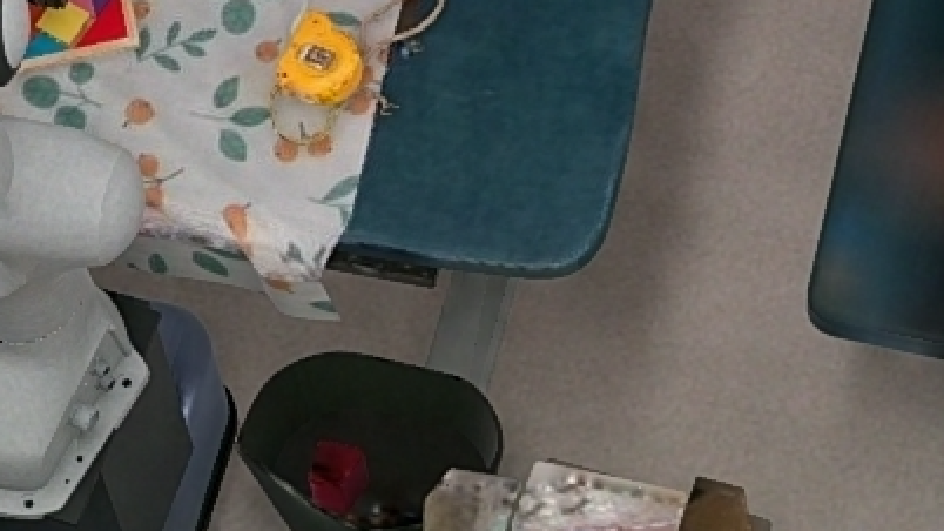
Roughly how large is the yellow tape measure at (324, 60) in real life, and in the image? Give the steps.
Actual span ≈ 7.0 cm
Endpoints: (304, 100), (341, 30)
Span in the image = √((341 − 304)² + (100 − 30)²) = 79 px
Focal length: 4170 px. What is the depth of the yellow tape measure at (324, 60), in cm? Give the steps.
Depth = focal length × actual span ÷ span in the image = 4170 × 7.0 ÷ 79 = 369.5 cm
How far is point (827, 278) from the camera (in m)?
3.898
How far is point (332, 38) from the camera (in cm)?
367.0
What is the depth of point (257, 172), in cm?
365.4
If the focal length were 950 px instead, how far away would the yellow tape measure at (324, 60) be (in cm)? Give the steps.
Depth = focal length × actual span ÷ span in the image = 950 × 7.0 ÷ 79 = 84.2 cm
